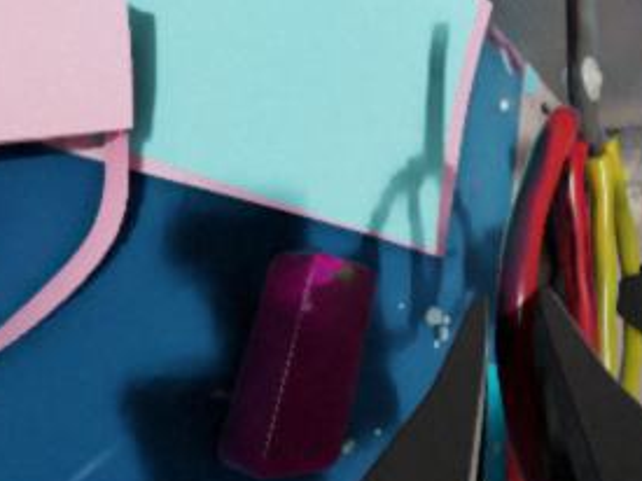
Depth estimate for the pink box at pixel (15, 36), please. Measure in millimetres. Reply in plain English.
The range from the camera to the pink box at pixel (15, 36) is 148 millimetres.

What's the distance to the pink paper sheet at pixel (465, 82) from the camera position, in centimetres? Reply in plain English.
In camera coordinates, the pink paper sheet at pixel (465, 82) has a depth of 34.7 centimetres.

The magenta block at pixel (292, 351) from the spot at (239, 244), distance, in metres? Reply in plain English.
distance from the magenta block at pixel (292, 351) to the spot at (239, 244) is roughly 0.053 metres

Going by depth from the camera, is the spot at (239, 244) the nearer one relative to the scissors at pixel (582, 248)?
No

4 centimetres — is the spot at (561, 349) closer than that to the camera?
No

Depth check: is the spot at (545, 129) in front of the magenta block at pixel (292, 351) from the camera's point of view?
Yes

